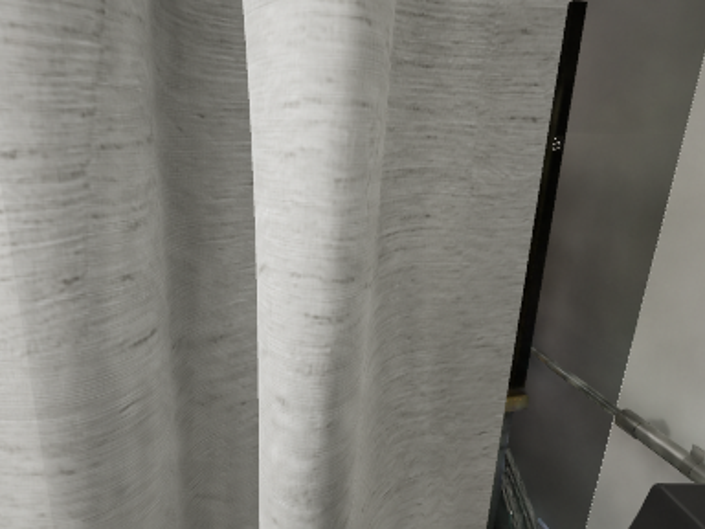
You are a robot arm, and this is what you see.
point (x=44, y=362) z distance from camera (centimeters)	13
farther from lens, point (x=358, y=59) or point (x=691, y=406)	point (x=691, y=406)
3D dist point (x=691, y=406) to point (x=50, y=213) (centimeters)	108
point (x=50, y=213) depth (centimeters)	12
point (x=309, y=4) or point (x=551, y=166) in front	point (x=309, y=4)
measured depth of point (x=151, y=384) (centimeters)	16
